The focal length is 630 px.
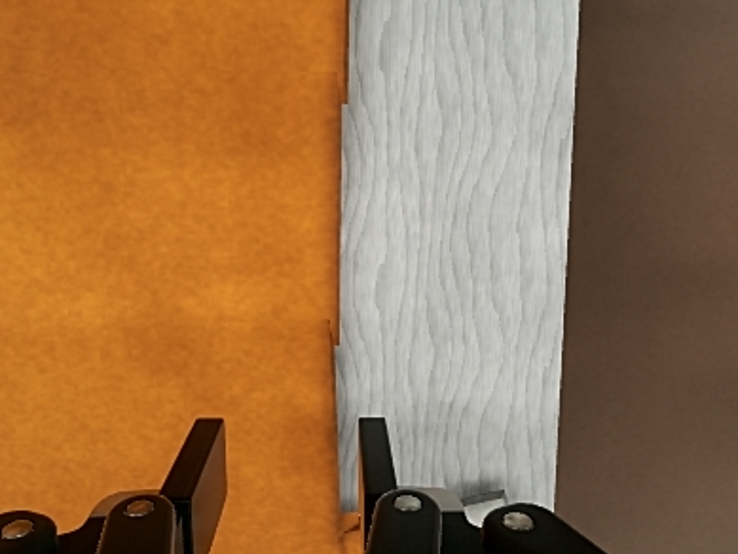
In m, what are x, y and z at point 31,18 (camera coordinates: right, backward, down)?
(-0.085, -0.151, -0.065)

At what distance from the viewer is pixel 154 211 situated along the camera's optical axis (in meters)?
0.164

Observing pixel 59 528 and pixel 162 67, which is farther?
pixel 59 528

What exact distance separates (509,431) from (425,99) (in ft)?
0.322

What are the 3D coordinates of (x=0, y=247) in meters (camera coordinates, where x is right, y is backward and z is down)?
(-0.099, -0.164, -0.008)

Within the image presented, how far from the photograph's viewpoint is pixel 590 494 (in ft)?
1.001

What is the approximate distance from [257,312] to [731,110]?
220mm

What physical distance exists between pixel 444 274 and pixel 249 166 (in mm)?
61

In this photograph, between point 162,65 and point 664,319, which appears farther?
point 664,319

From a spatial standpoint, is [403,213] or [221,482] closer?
[221,482]

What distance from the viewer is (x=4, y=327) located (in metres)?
0.169

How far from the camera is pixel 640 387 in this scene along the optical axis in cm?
29.4

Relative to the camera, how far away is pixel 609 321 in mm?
286

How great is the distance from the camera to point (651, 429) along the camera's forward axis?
29.9cm

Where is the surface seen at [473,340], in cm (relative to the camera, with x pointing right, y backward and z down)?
(2.9, -18.1, 1.8)

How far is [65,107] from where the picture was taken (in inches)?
6.17

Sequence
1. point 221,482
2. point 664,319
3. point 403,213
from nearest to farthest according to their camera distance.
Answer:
point 221,482 → point 403,213 → point 664,319

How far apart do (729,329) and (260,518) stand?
0.734ft

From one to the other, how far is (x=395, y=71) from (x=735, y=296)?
0.679ft

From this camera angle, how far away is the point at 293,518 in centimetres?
18.6

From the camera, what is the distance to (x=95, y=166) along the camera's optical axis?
6.31 inches

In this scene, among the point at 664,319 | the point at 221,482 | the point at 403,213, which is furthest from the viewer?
the point at 664,319
